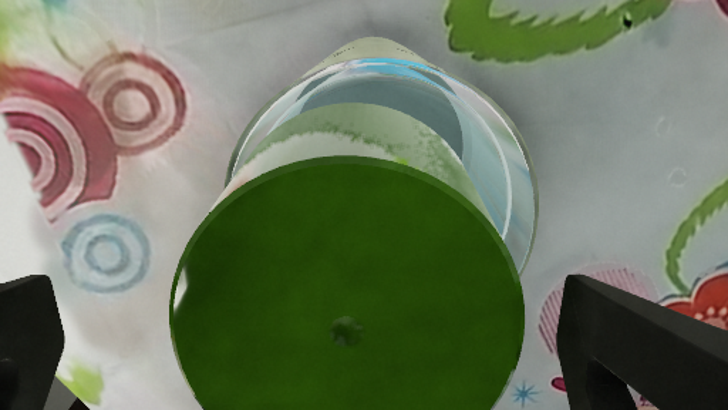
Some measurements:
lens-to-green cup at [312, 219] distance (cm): 9.0
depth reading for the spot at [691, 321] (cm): 7.8
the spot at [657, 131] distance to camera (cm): 20.5
